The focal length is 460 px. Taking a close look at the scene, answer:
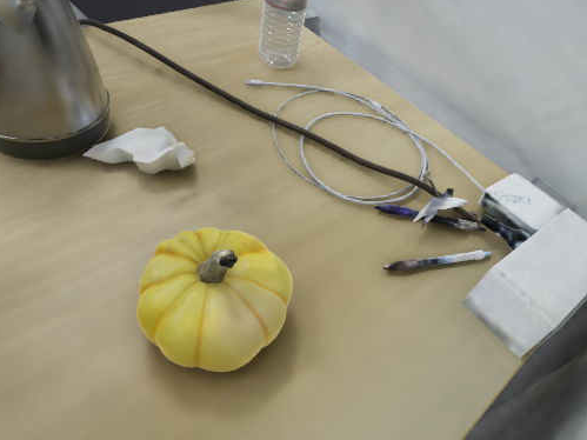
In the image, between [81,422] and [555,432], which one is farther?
[555,432]

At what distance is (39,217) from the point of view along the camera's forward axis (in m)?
0.475

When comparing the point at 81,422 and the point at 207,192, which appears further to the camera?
the point at 207,192

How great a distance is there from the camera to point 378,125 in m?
0.672

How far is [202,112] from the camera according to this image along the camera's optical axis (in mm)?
626

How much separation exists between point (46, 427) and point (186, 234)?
17.6 cm

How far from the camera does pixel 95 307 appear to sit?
419 mm

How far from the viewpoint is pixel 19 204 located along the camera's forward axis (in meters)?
0.482

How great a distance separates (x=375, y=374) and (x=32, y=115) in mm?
423

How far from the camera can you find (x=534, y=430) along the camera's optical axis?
62.4 cm

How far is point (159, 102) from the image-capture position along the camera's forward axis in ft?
2.047

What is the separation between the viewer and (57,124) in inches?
19.57

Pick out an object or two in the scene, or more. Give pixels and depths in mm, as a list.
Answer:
- clear water bottle (282,15): 660 mm
- white charging cable (288,85): 692 mm
- black cord (244,105): 634 mm
- pen (446,221): 547 mm
- white box (531,273): 446 mm
- yellow pumpkin (239,304): 369 mm

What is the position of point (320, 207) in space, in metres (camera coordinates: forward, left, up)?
(0.543, -0.033, 0.015)

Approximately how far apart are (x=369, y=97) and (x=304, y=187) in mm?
246

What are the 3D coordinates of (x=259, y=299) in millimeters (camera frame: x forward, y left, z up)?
(375, 27, -65)

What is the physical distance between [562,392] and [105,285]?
64.4 centimetres

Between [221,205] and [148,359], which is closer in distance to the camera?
[148,359]
